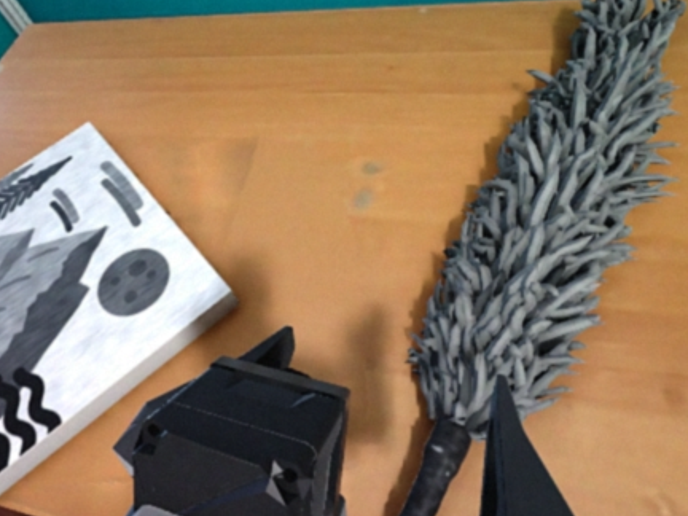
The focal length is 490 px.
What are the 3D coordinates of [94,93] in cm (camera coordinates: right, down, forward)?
(-31.4, -20.7, 59.6)

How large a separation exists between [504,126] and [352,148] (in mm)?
143

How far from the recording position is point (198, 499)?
6.5 centimetres

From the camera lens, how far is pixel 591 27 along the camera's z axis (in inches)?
17.59

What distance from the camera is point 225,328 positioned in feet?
1.315

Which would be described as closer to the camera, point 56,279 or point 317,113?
point 56,279

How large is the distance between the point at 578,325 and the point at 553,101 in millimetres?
189

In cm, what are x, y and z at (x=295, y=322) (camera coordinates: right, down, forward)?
(-4.0, 5.2, 39.5)

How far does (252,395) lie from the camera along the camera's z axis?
7.6 cm

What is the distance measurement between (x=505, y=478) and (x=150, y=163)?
0.483 meters

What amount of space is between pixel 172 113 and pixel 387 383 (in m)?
0.395

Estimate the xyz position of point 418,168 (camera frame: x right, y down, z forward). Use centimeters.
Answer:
(6.7, -8.4, 45.9)

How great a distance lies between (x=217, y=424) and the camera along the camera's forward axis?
68 mm

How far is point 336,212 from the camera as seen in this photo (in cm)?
44.6

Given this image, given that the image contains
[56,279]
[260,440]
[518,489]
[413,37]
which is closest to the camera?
[260,440]

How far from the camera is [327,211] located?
449mm

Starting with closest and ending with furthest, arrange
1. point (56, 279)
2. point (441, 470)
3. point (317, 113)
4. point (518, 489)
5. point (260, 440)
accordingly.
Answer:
point (260, 440)
point (518, 489)
point (441, 470)
point (56, 279)
point (317, 113)

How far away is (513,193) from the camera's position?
36.2 centimetres

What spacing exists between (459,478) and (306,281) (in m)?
0.187

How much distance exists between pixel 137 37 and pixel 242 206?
1.169ft

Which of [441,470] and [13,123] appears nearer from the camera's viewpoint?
[441,470]

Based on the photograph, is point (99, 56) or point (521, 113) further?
point (99, 56)

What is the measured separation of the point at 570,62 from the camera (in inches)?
16.74
